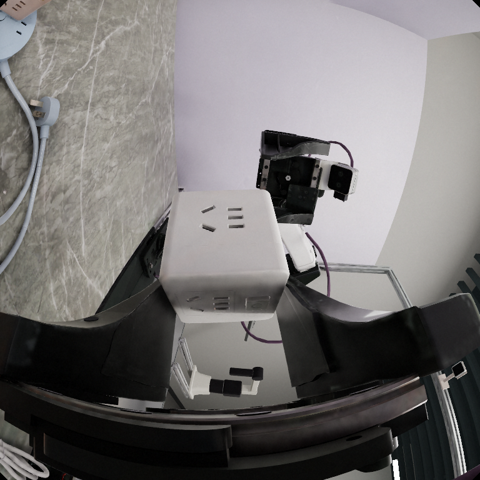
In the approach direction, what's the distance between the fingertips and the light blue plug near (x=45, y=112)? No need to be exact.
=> 15 centimetres.
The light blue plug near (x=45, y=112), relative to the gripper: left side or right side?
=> Left.
